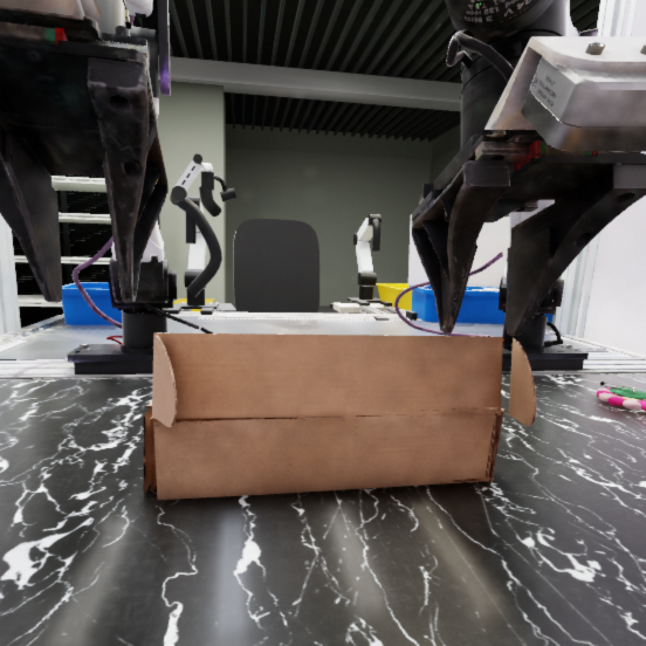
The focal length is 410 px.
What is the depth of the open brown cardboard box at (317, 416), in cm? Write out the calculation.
Real span: about 26.4 cm
Edge pixels: (144, 415), (503, 419)
Apparent span = sqrt((503 - 144)^2 + (419 - 415)^2) = 359 px
Distance from the camera = focal length * real span / apparent span = 410 * 26.4 / 359 = 30.2 cm
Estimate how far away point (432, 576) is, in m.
0.229
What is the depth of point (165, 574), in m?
0.226
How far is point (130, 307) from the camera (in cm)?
58.1
